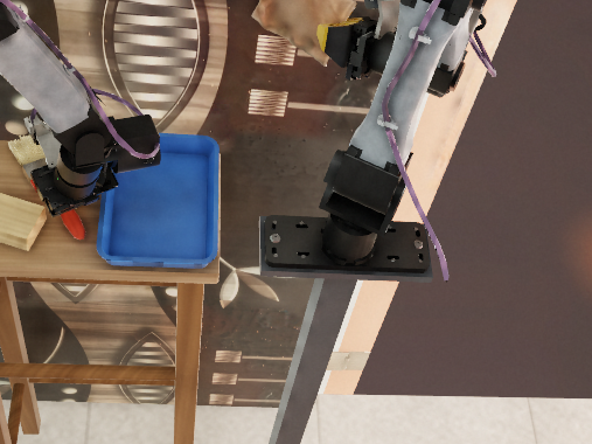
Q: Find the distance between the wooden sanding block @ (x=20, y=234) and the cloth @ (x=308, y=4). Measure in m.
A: 0.51
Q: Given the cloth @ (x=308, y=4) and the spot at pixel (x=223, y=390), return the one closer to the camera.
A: cloth @ (x=308, y=4)
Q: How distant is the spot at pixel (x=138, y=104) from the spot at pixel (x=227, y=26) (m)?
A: 0.23
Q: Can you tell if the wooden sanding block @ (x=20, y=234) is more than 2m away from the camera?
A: no
